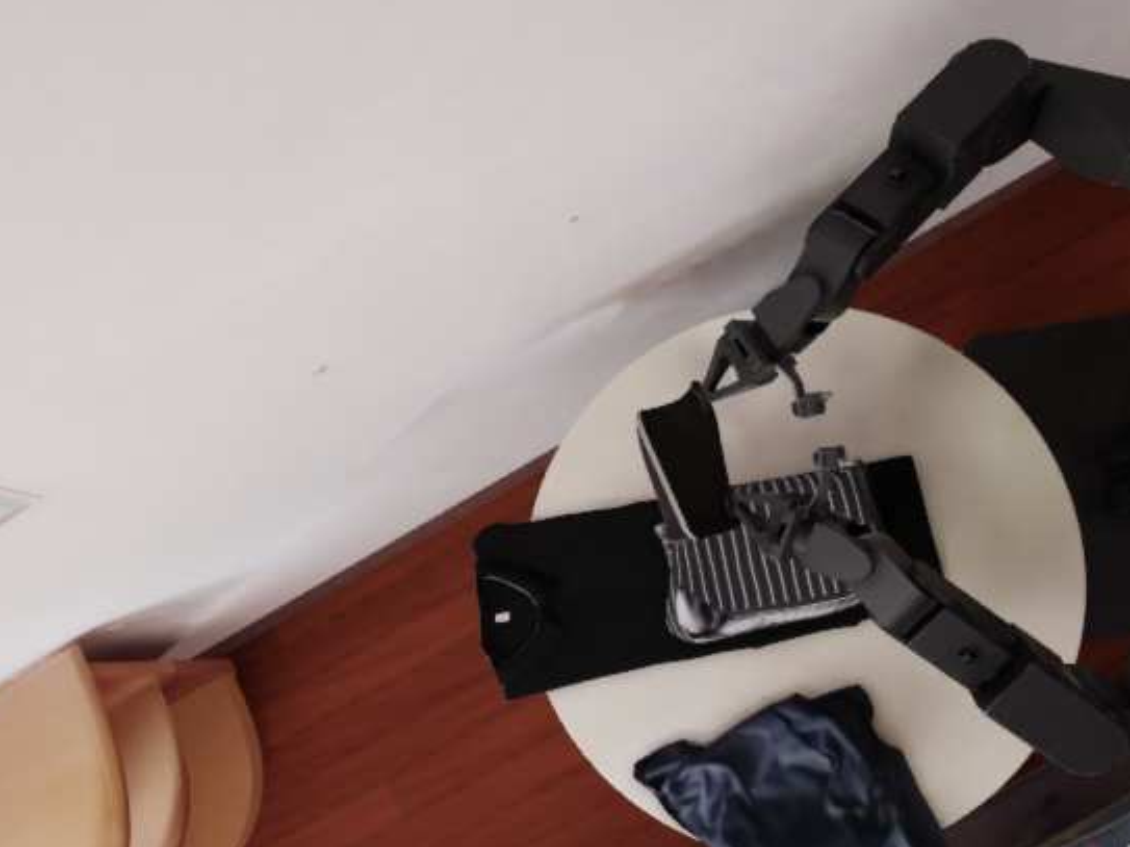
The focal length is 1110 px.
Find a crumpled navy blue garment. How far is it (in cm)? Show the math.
Position in the image: (781, 802)
Edges: (705, 844), (907, 763)
Size in pixels = sqrt((907 - 705)^2 + (844 - 763)^2) = 218 px
Actual size ≈ 30.9 cm
Distance from the camera = focal length * actual size / size in pixels = 1110 * 30.9 / 218 = 157.3 cm
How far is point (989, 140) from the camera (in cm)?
122.9
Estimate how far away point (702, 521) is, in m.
1.305
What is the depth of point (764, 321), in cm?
122.6
